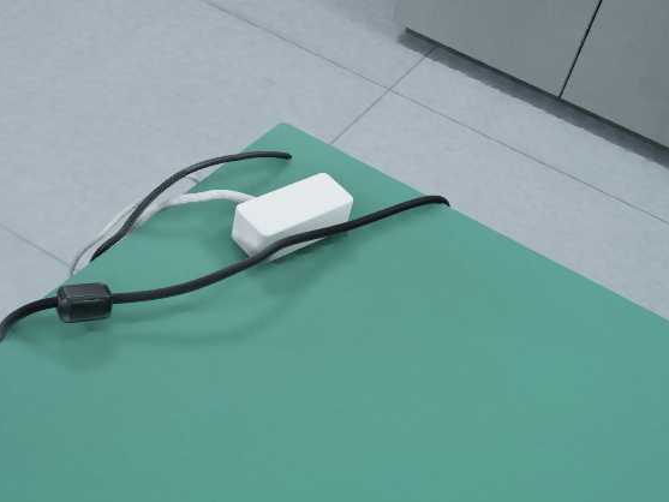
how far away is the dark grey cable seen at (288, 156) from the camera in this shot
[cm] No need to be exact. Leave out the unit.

50

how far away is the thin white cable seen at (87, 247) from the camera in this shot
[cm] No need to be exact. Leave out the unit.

42

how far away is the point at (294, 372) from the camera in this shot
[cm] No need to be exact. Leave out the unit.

40

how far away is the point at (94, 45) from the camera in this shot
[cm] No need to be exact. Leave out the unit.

188

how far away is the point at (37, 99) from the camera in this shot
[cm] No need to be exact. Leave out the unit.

172

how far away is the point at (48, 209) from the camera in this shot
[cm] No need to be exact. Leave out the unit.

152

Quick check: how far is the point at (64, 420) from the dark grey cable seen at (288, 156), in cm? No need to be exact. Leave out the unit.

20

